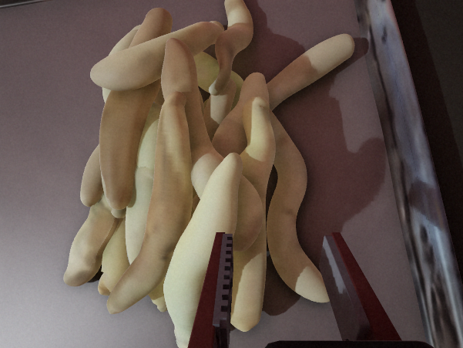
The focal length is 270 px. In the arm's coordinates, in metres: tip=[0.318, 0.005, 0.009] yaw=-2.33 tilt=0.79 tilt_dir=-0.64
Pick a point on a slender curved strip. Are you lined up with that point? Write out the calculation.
Slender curved strip: pixel (156, 252)
Spot straight below the gripper: (277, 255)
Offset right in the picture ≈ -0.078 m
Offset up in the picture ≈ 0.001 m
Picture right, in the arm's axes = (cos(yaw), sin(yaw)) = (cos(-2.33), sin(-2.33)) = (-0.688, -0.725)
Picture up, in the arm's axes = (-sin(yaw), cos(yaw)) = (0.725, -0.688)
Move = offset right × picture right + offset up × picture up = -0.078 × (-0.688, -0.725) + 0.001 × (0.725, -0.688) = (0.054, 0.056) m
New position = tip + move = (0.318, 0.005) + (0.054, 0.056) = (0.372, 0.061) m
Distance to move = √(0.054² + 0.056²) = 0.078 m
Lined up (within 0.02 m)? 0.078 ≥ 0.02, so no
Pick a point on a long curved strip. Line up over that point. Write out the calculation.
Long curved strip: pixel (280, 228)
Spot straight below the gripper: (277, 255)
Offset right in the picture ≈ 0.003 m
Offset up in the picture ≈ 0.020 m
Picture right, in the arm's axes = (cos(yaw), sin(yaw)) = (cos(-2.33), sin(-2.33)) = (-0.688, -0.725)
Picture up, in the arm's axes = (-sin(yaw), cos(yaw)) = (0.725, -0.688)
Move = offset right × picture right + offset up × picture up = 0.003 × (-0.688, -0.725) + 0.020 × (0.725, -0.688) = (0.012, -0.016) m
New position = tip + move = (0.318, 0.005) + (0.012, -0.016) = (0.330, -0.011) m
Distance to move = √(0.012² + (-0.016)²) = 0.02000 m
Lined up before the move (within 0.02 m)? 0.02000 ≥ 0.02, so no
